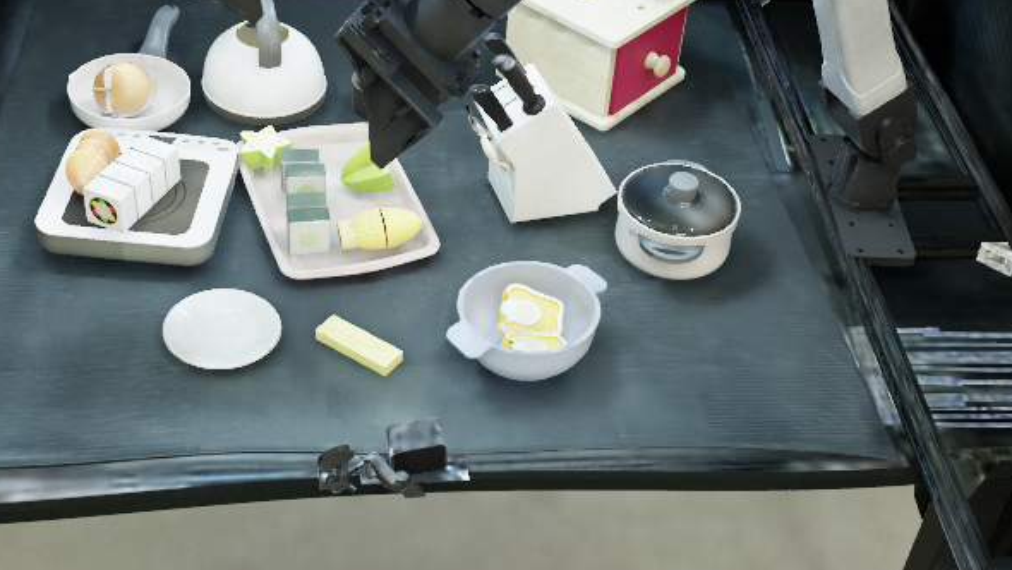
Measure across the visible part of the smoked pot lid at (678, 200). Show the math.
True size ≈ 10.8 cm
Edge pixels: (621, 200), (735, 200)
Apparent size = 735 - 621 = 114 px
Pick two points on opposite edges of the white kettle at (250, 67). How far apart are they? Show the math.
True size ≈ 11.8 cm
Edge pixels: (206, 99), (301, 32)
Apparent size = √((301 - 206)² + (99 - 32)²) = 116 px
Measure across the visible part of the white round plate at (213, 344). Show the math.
True size ≈ 9.9 cm
Edge pixels: (162, 328), (281, 328)
Apparent size = 281 - 162 = 119 px
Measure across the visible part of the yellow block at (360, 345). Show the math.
True size ≈ 7.8 cm
Edge pixels: (320, 325), (397, 365)
Apparent size = √((397 - 320)² + (365 - 325)²) = 87 px
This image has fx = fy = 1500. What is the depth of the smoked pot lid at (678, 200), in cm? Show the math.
Distance = focal length · true size / apparent size = 1500 · 10.8 / 114 = 142.1 cm
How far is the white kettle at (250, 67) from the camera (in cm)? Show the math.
Distance = focal length · true size / apparent size = 1500 · 11.8 / 116 = 152.6 cm
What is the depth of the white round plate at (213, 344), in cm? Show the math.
Distance = focal length · true size / apparent size = 1500 · 9.9 / 119 = 124.8 cm
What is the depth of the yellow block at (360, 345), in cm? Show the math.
Distance = focal length · true size / apparent size = 1500 · 7.8 / 87 = 134.5 cm
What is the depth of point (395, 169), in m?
1.464
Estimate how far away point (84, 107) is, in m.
1.497
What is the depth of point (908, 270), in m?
1.447
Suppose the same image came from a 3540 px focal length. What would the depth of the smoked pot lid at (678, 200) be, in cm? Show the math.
Distance = focal length · true size / apparent size = 3540 · 10.8 / 114 = 335.4 cm
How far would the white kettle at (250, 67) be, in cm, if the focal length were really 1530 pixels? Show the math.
Distance = focal length · true size / apparent size = 1530 · 11.8 / 116 = 155.6 cm
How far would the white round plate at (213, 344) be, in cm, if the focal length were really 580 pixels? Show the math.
Distance = focal length · true size / apparent size = 580 · 9.9 / 119 = 48.3 cm
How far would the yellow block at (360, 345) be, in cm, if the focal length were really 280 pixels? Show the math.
Distance = focal length · true size / apparent size = 280 · 7.8 / 87 = 25.1 cm
